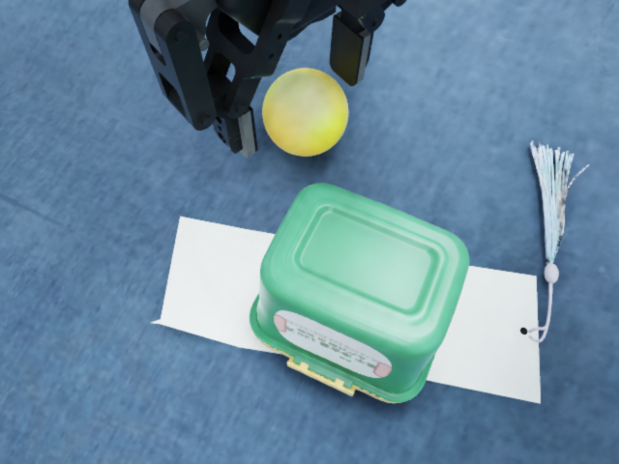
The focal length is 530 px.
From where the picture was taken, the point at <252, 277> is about 0.29m away.
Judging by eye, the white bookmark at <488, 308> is 0.28m from the camera.
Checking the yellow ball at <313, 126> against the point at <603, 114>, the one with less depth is the yellow ball at <313, 126>.
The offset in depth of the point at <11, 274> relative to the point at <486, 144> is -0.04m.
